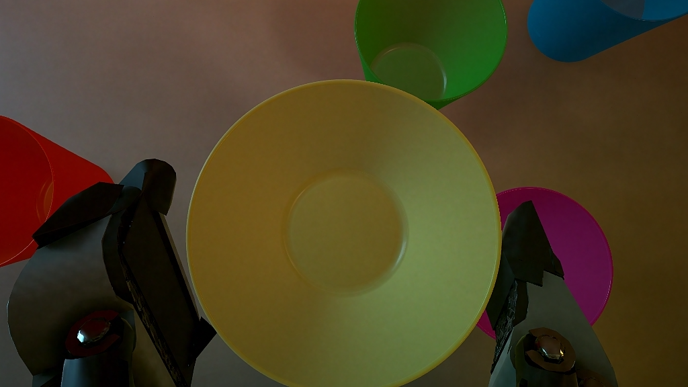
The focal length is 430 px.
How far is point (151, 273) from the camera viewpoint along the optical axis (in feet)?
0.309

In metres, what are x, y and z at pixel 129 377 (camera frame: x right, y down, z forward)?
(-0.034, 0.029, 0.068)

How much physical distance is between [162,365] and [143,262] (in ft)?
0.078

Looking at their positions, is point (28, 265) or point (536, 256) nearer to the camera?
point (28, 265)

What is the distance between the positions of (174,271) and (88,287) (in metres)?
0.033

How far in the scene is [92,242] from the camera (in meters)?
0.080

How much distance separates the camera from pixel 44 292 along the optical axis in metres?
0.075

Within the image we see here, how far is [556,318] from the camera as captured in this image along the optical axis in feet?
0.299

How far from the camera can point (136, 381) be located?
3.04 inches

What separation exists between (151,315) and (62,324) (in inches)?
0.79

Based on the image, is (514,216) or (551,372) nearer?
(551,372)

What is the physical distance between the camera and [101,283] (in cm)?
7.8

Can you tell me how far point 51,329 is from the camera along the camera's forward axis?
0.077 meters

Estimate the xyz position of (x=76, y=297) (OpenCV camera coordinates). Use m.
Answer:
(-0.048, 0.019, 0.077)

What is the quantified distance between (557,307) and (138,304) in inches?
3.48

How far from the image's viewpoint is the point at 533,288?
0.318 feet

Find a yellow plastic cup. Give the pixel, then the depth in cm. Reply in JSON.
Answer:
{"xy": [332, 285], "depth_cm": 18.7}
